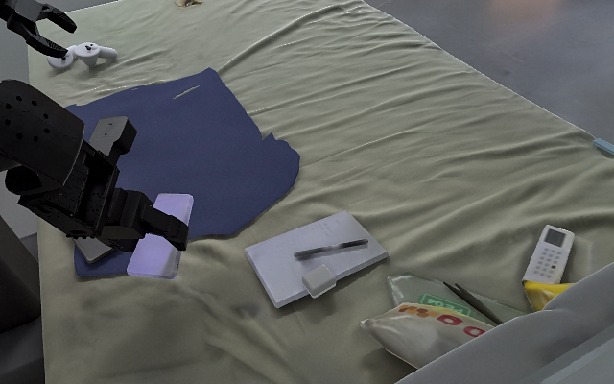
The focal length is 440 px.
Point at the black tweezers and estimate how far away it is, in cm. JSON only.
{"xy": [486, 312], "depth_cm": 68.0}
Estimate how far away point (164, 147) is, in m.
1.06
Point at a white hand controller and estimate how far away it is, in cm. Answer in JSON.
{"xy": [89, 49], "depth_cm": 134.2}
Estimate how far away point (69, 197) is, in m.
0.49
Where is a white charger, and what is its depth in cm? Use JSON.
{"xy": [313, 284], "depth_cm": 71.6}
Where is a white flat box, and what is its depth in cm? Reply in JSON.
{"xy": [336, 229], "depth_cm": 82.8}
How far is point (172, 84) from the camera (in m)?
1.27
